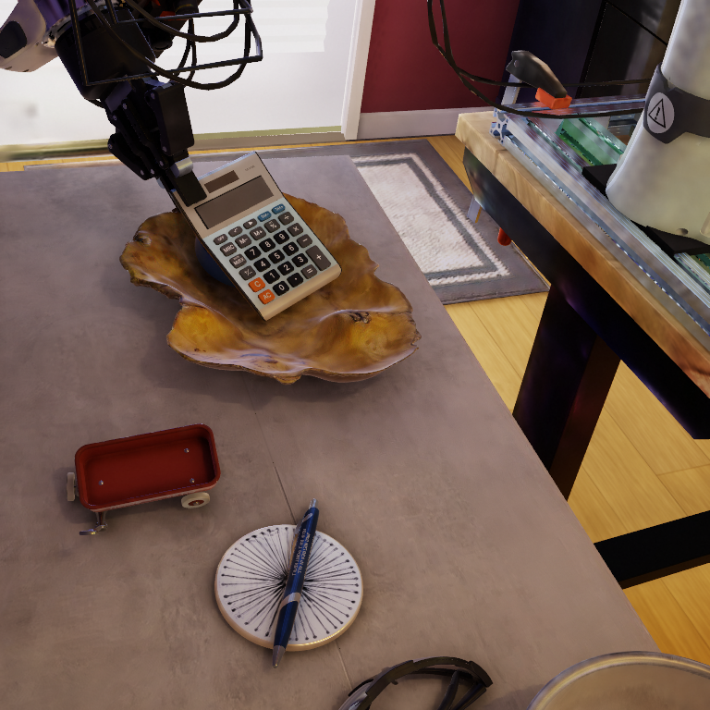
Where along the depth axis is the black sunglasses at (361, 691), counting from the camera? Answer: 23.5 inches.
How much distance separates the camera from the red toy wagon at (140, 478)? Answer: 28.2 inches.
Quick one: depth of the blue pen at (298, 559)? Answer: 27.1 inches.
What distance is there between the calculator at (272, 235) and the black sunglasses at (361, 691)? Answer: 17.6 inches.
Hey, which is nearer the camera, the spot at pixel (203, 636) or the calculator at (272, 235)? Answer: The spot at pixel (203, 636).
